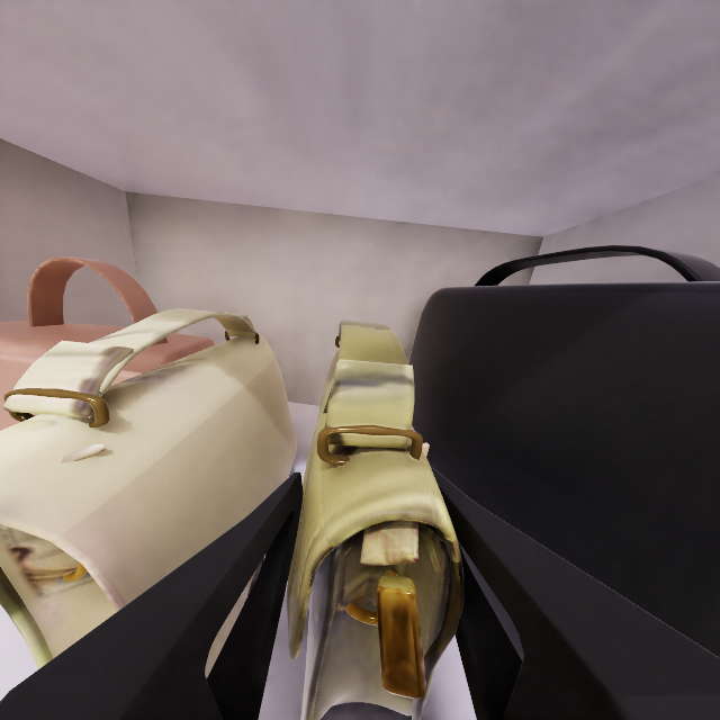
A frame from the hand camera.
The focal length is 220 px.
Tell me the distance from the viewpoint to point (x=89, y=506). In meters, please. A rough figure will do.
0.07 m
How far away does the olive green handbag located at (x=413, y=584) sit from the point where this was shot? In meters, please. A rough figure will do.
0.05 m
If I'm looking through this camera, how far away is point (x=259, y=659)? In meters, please. A rough figure will do.
0.06 m
depth from camera for point (x=384, y=320)
In meters, please. A rough figure will do.
0.36 m
Who's farther from the camera here, point (x=90, y=489) or point (x=469, y=234)?
point (x=469, y=234)
